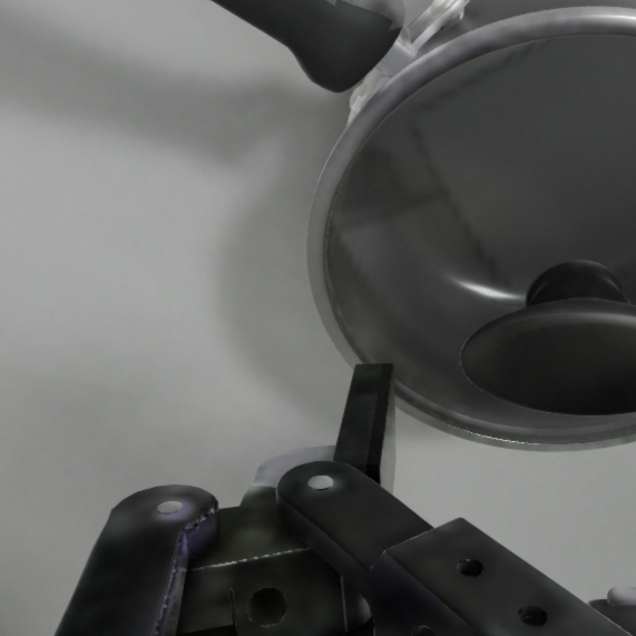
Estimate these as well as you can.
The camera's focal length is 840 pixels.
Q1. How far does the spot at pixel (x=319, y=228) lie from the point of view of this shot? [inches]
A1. It's about 9.4 inches away.

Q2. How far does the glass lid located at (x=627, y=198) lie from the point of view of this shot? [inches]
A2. It's about 8.2 inches away.

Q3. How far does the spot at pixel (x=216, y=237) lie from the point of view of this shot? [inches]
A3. It's about 13.5 inches away.

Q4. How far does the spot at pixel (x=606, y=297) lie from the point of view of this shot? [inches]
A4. It's about 8.3 inches away.

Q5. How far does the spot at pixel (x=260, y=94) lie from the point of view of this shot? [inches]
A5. It's about 11.8 inches away.

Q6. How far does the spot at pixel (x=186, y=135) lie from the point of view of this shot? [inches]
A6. It's about 12.4 inches away.

